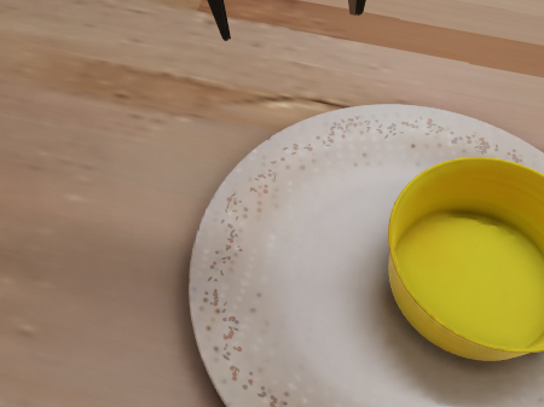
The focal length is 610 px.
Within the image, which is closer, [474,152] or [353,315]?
[353,315]

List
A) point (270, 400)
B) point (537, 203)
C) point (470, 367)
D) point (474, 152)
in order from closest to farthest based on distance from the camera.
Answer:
point (270, 400)
point (470, 367)
point (537, 203)
point (474, 152)

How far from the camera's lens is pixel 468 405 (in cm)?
32.2

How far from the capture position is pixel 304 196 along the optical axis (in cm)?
38.4

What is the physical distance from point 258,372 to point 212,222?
9.2 centimetres

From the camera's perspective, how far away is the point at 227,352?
0.319m

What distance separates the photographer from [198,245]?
1.146 ft

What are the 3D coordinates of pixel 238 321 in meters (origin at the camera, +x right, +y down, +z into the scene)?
(-0.018, 0.065, 0.331)

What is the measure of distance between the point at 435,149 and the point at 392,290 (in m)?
0.108

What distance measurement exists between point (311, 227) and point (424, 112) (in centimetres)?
11.3

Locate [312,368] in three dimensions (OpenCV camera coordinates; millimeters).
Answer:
(22, 89, 328)

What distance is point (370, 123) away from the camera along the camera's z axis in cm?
40.6

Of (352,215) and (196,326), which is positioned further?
(352,215)

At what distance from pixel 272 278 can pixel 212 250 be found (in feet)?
0.127

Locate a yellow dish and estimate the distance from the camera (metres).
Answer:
(522,234), 0.373 metres

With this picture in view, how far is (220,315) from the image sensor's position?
0.330m

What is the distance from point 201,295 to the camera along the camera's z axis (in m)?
0.334

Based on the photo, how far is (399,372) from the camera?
1.082 ft
